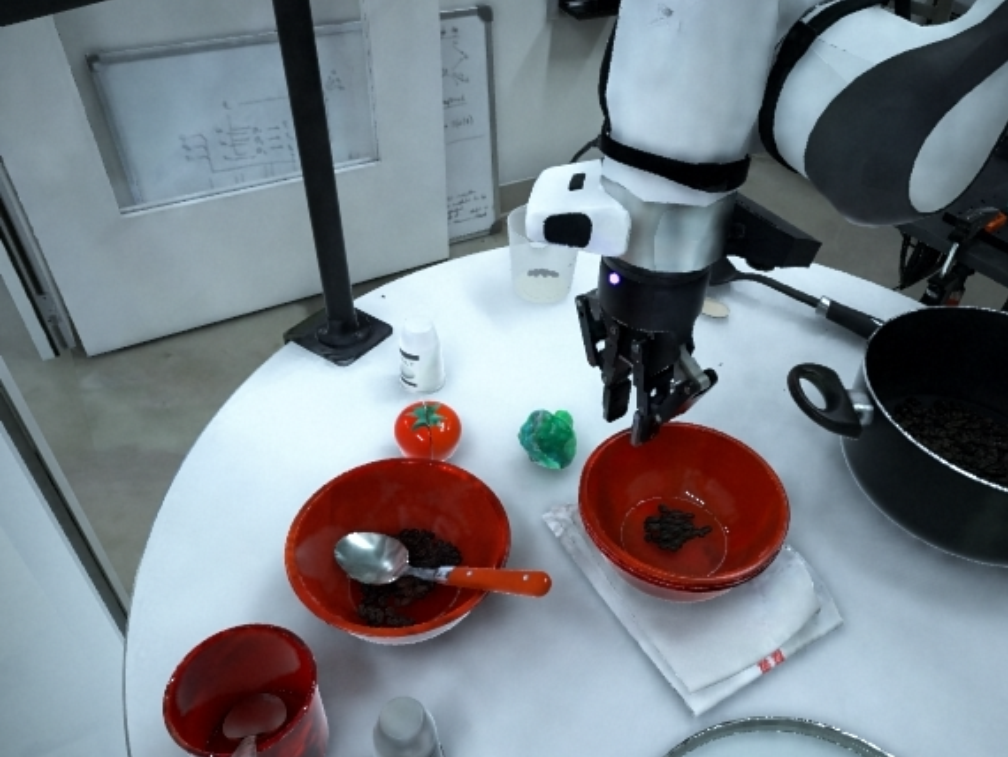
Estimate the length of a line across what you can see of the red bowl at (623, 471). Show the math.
True span ≈ 16.1 cm
Edge pixels: (580, 502), (788, 502)
Apparent span = 788 − 580 = 208 px
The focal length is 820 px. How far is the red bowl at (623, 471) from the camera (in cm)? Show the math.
Distance from the camera = focal length × true span / apparent span = 820 × 16.1 / 208 = 63.5 cm
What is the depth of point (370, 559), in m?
0.64
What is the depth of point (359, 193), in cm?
198.5
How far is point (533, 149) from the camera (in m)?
2.35
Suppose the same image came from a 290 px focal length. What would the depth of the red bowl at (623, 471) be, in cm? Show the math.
Distance from the camera = focal length × true span / apparent span = 290 × 16.1 / 208 = 22.4 cm
